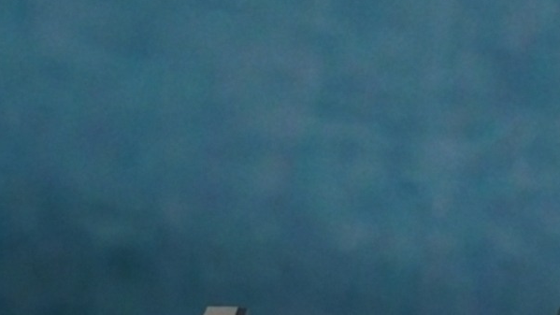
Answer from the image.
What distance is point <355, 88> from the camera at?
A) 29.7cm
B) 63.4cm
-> A
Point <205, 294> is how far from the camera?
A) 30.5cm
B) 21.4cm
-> A
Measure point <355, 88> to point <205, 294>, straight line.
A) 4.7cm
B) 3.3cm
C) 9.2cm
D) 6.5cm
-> D
